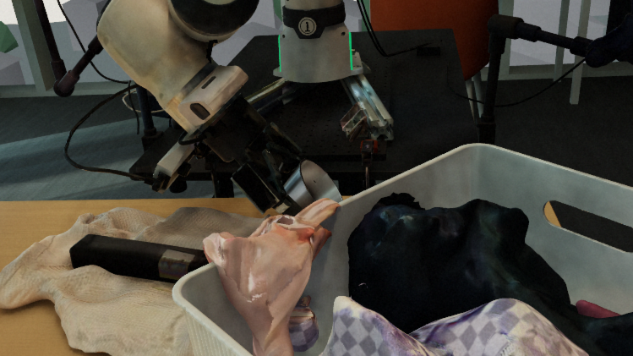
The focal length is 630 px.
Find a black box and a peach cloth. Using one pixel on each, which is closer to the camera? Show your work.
Black box: at (155, 263), depth: about 73.8 cm
Peach cloth: at (284, 249), depth: about 51.1 cm
Depths: 51.1 < 73.8
Closer: peach cloth
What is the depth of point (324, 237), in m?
0.561
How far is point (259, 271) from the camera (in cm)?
49.5
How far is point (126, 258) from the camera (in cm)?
74.7
